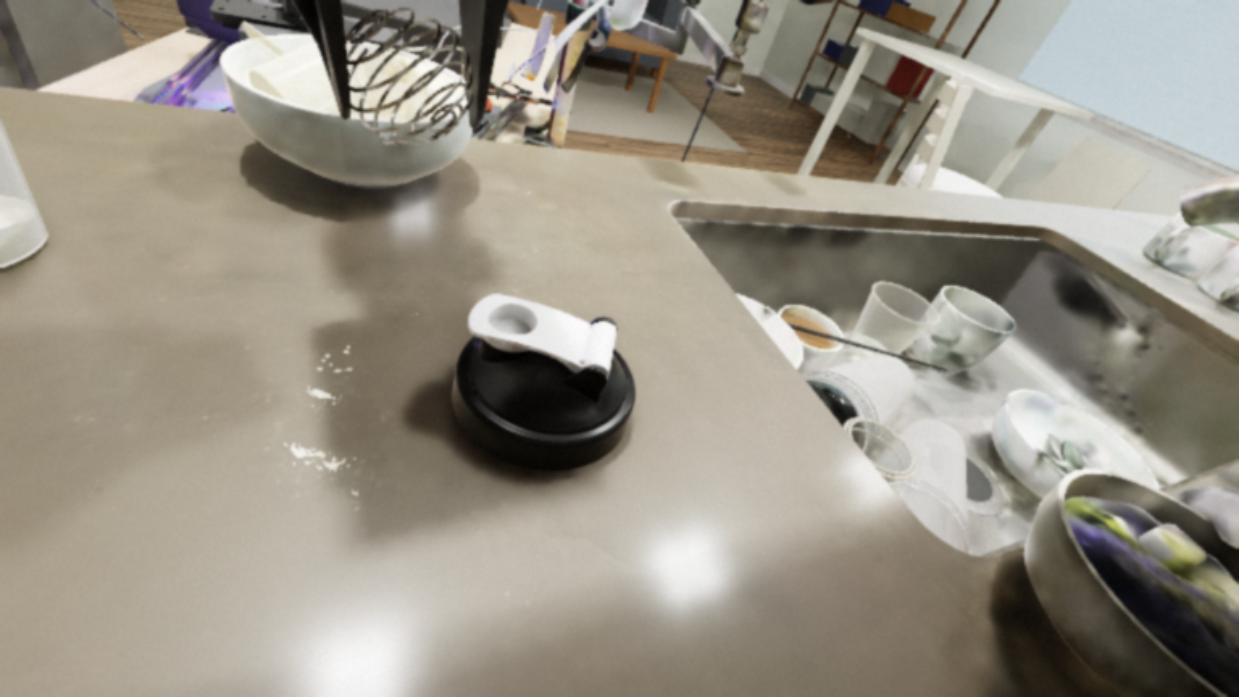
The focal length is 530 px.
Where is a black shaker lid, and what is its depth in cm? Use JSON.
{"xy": [546, 391], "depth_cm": 25.1}
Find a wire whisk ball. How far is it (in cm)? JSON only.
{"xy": [360, 23], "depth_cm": 20.2}
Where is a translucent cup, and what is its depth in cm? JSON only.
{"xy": [889, 318], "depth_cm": 70.0}
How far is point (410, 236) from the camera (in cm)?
37.1
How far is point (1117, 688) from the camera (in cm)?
23.0
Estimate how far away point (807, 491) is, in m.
0.290
